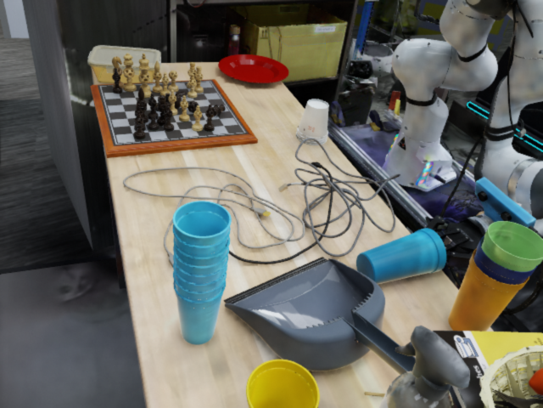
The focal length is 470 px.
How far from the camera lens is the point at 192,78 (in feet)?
4.39

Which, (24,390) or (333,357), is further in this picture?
(24,390)

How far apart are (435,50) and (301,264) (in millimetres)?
636

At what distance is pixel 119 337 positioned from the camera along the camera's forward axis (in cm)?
186.3

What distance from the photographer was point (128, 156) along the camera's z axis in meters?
1.12

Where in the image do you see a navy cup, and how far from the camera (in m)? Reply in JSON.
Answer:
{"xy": [507, 277], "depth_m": 0.702}

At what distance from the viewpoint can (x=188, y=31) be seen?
2.23 metres

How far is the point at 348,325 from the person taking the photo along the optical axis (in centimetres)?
70.3

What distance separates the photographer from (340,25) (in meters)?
2.23

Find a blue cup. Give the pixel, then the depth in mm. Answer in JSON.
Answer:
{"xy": [208, 259], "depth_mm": 614}

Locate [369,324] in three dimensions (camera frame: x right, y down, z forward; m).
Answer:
(0.147, 0.180, 0.708)

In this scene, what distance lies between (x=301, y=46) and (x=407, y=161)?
1.10m

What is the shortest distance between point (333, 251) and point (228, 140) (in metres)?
0.43

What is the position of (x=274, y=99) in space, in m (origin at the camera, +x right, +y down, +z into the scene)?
(0.009, -0.324, 1.471)

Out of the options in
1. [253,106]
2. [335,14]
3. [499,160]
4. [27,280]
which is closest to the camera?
[499,160]

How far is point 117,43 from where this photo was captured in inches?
68.72

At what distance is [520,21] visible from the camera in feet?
2.75

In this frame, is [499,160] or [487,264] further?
[499,160]

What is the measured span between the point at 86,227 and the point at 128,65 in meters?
1.16

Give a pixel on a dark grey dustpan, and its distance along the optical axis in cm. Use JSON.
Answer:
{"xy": [295, 311], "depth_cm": 79.9}
